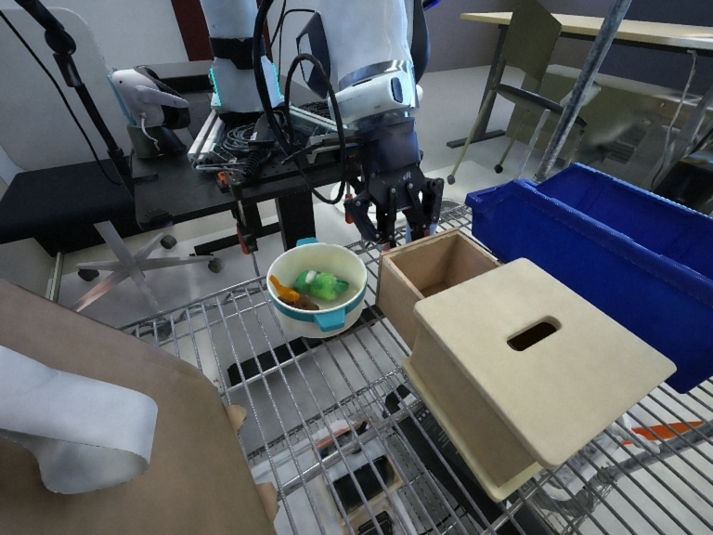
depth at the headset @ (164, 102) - 578 millimeters
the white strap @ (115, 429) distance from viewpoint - 145 millimeters
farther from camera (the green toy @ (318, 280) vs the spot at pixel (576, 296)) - The green toy @ (318, 280)
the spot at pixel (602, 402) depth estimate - 216 millimeters
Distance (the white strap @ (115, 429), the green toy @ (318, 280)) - 276 millimeters
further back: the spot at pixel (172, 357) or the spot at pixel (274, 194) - The spot at pixel (274, 194)
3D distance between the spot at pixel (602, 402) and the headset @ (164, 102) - 769 millimeters
